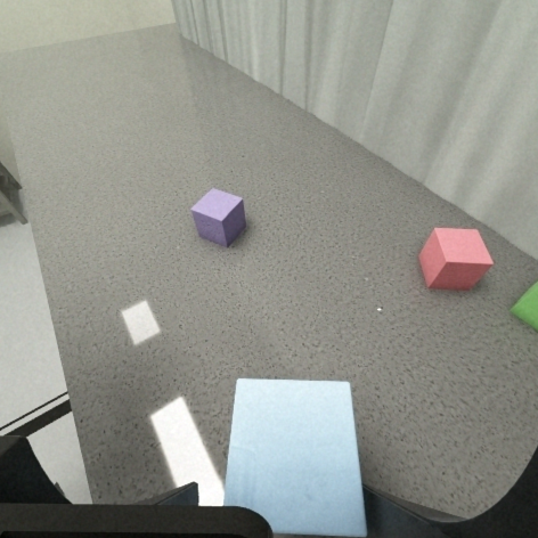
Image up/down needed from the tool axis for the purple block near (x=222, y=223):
up
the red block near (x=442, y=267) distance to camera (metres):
0.338
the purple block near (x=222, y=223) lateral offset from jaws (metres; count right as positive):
-0.074
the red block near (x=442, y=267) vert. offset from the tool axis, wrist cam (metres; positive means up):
0.057
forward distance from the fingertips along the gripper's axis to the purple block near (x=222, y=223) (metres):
0.280
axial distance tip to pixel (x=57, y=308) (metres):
0.233
